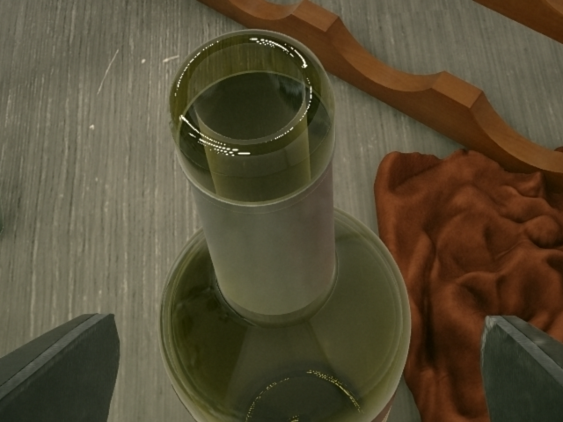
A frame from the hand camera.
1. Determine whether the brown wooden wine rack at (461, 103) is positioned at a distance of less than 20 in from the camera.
Yes
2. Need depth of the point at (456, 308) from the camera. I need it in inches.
14.6
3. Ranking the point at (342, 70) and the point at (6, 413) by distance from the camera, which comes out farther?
point at (342, 70)
